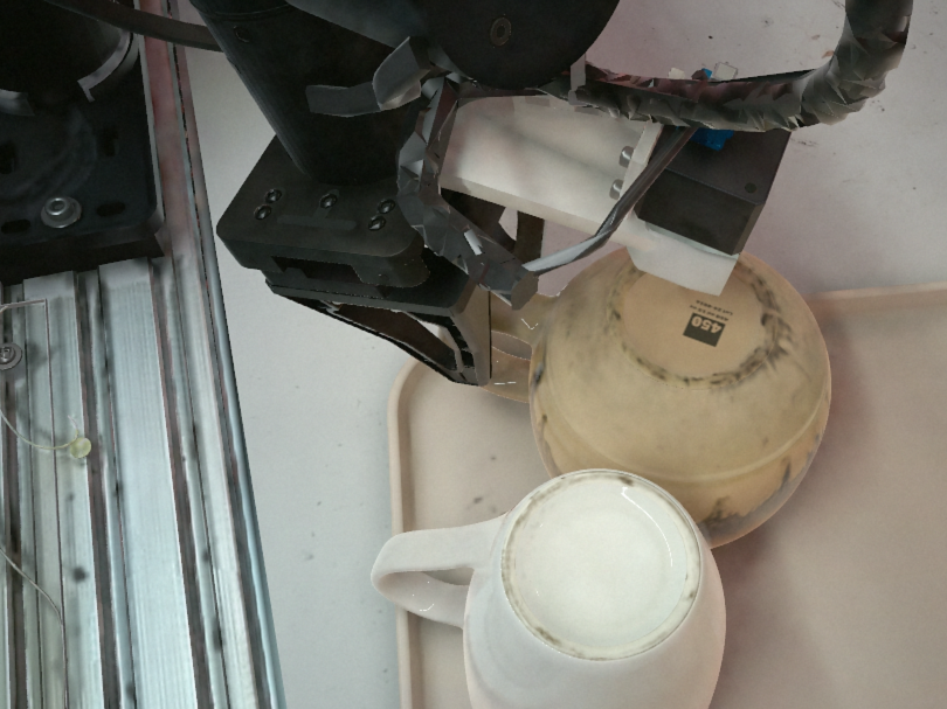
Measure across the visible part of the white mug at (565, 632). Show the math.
Real span ≈ 8.0 cm
Endpoints: (465, 669), (720, 576)
Span in the image = √((720 − 465)² + (669 − 576)²) = 271 px
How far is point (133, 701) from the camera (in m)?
0.399
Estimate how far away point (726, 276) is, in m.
0.311
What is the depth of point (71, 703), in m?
0.389
